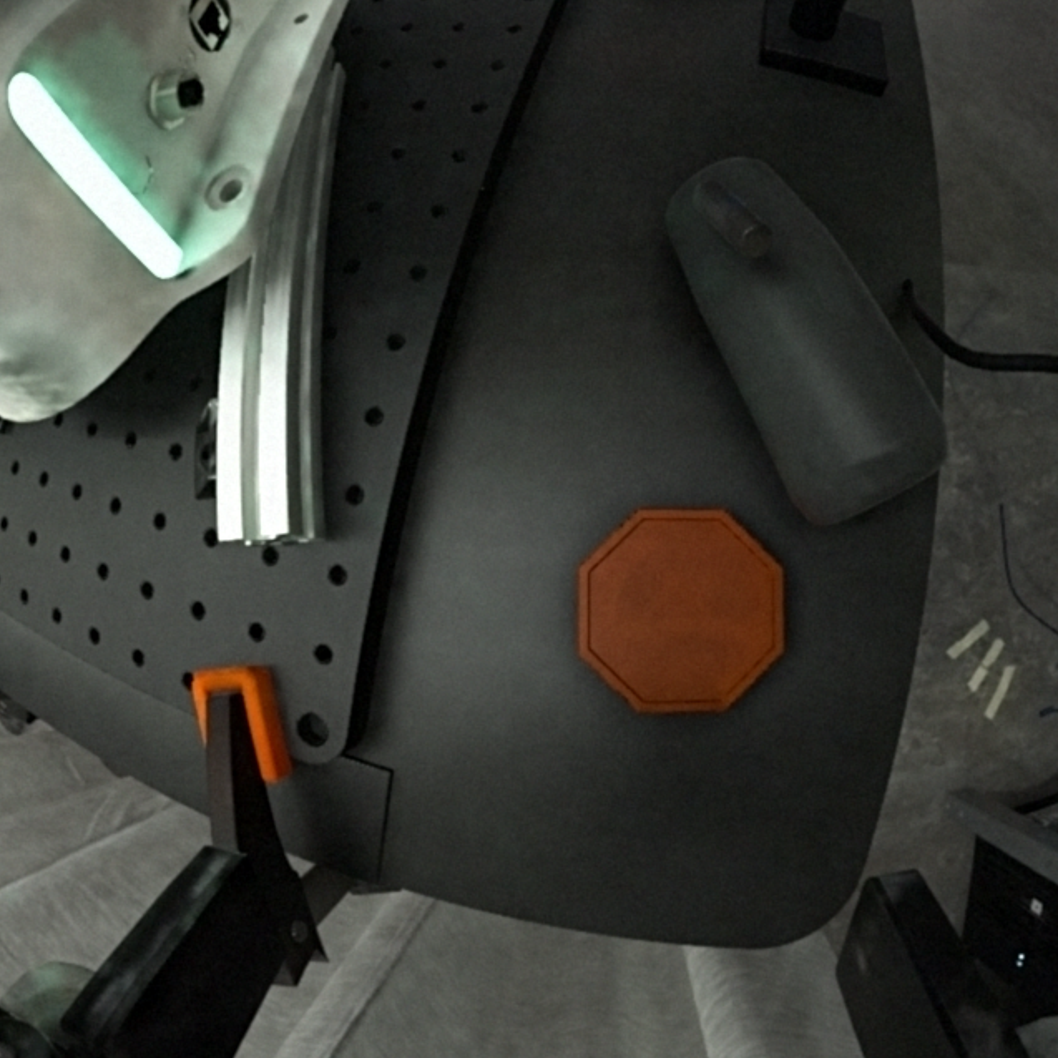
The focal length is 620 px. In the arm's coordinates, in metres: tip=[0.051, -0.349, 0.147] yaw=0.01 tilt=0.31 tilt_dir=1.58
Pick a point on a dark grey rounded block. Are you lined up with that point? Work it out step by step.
Dark grey rounded block: at (739, 259)
Going straight down, the gripper lands at: (582, 720)
Error right in the picture ≈ 0.044 m
Error up in the picture ≈ 0.132 m
Picture right, in the arm's axes = (cos(yaw), sin(yaw)) = (cos(0.01), sin(0.01)) = (1.000, 0.010)
Picture up, in the arm's axes = (-sin(yaw), cos(yaw)) = (-0.010, 1.000)
Move = error right × picture right + error up × picture up = 0.044 × (1.000, 0.010) + 0.132 × (-0.010, 1.000) = (0.043, 0.132) m
New position = tip + move = (0.051, -0.349) + (0.043, 0.132) = (0.094, -0.217) m
Length of the move = √(0.043² + 0.132²) = 0.139 m
Lined up (within 0.02 m)? 0.139 ≥ 0.02, so no
